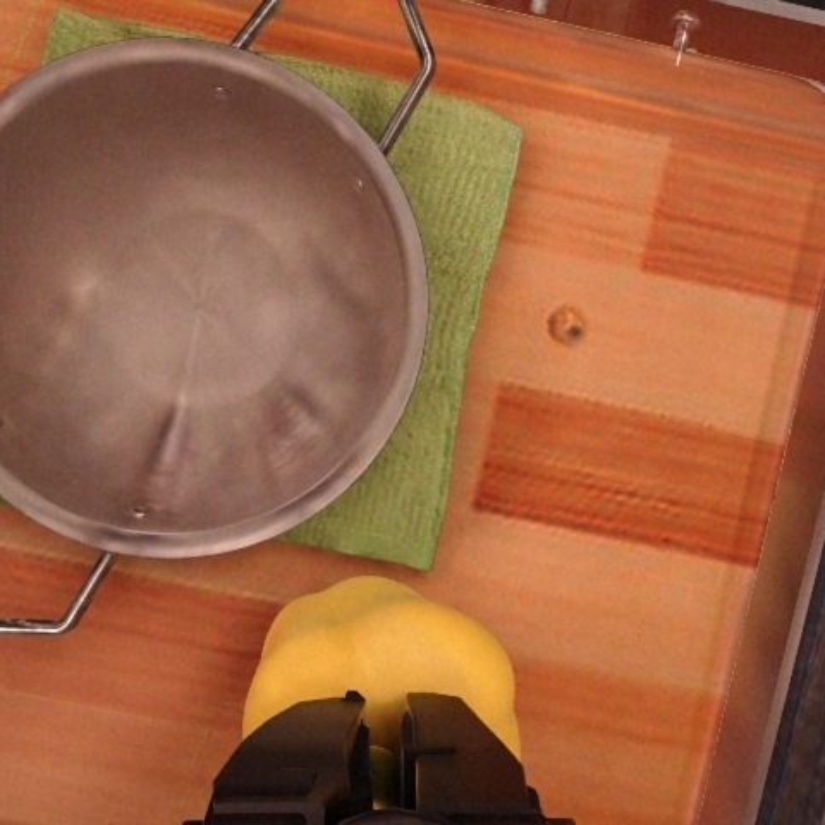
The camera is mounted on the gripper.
Where is the silver metal wok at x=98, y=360 vertically relative to where my hand is pointing, in the wrist camera image?
1. up by 65 millimeters 2. down by 65 millimeters
1.
How far do I need to slide sideways to line up with the silver metal wok?
1. right by 65 millimeters 2. left by 65 millimeters
2.
how far forward must the claw go to be level with the silver metal wok
1. 62 millimeters 2. 111 millimeters
1.
